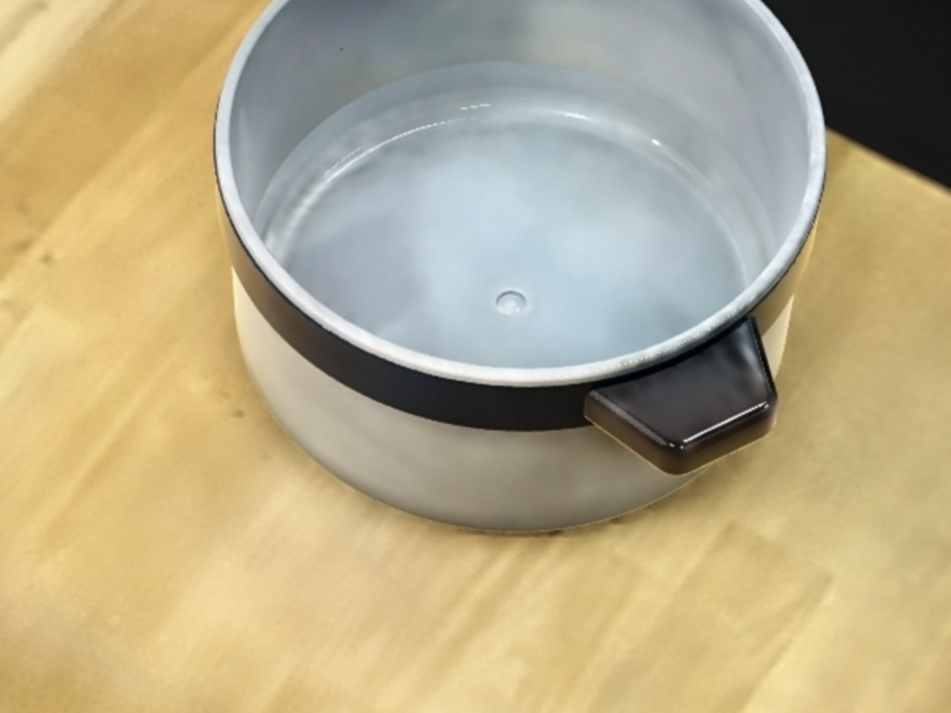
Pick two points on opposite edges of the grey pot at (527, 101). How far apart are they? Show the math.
Physical size ≈ 12.0 cm
Edge pixels: (213, 163), (804, 270)
Apparent size = √((804 - 213)² + (270 - 163)²) = 601 px
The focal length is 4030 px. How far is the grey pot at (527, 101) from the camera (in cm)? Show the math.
Depth = focal length × physical size / apparent size = 4030 × 12.0 / 601 = 80.5 cm
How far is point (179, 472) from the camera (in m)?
0.836
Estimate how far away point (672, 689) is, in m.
0.807
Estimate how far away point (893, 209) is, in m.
0.884
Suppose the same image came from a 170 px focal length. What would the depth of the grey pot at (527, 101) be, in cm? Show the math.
Depth = focal length × physical size / apparent size = 170 × 12.0 / 601 = 3.4 cm
